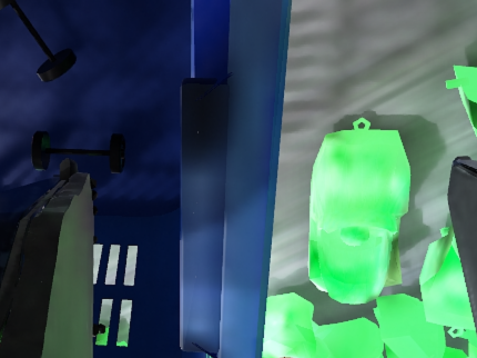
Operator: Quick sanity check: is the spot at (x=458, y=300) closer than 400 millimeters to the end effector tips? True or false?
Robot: True.
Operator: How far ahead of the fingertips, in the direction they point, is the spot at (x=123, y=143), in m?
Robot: 0.135 meters.
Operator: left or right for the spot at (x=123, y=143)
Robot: Left.
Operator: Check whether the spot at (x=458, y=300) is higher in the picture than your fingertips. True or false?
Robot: False.
